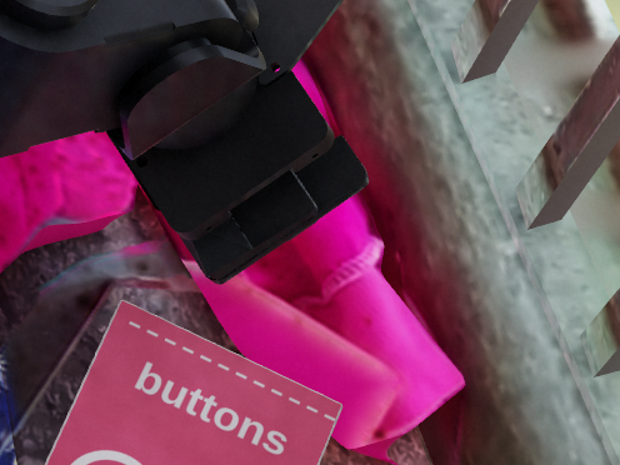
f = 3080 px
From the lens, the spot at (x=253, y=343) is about 115.7 cm away.
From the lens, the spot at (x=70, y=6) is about 93.0 cm away.
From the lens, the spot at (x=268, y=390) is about 110.6 cm away.
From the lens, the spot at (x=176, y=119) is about 100.9 cm away.
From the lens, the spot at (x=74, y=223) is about 115.6 cm away.
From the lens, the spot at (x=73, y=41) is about 93.9 cm away.
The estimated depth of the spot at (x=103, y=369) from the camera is 109.3 cm.
